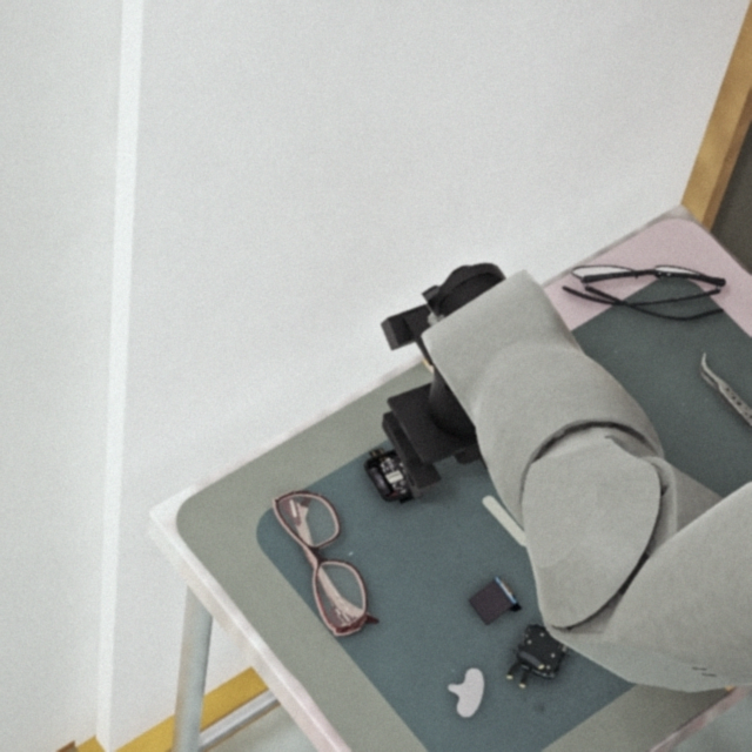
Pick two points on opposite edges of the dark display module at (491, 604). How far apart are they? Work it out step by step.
Actual size ≈ 3.2 cm
Endpoints: (479, 614), (510, 591)
Apparent size = √((510 − 479)² + (614 − 591)²) = 39 px
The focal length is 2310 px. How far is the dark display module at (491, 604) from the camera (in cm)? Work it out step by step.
Depth = focal length × actual size / apparent size = 2310 × 3.2 / 39 = 189.5 cm
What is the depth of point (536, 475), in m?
1.360
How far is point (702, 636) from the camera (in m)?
1.177
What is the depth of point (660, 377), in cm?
200.2
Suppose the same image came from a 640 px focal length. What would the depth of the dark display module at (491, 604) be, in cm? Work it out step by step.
Depth = focal length × actual size / apparent size = 640 × 3.2 / 39 = 52.5 cm
